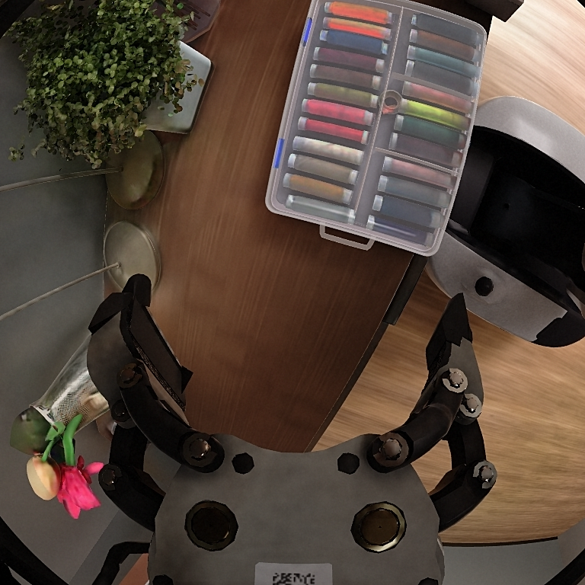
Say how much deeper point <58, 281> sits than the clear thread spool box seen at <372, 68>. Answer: roughly 13.0 centimeters
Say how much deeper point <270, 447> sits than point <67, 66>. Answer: roughly 33.4 centimeters
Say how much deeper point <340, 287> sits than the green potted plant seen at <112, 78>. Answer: roughly 17.8 centimeters
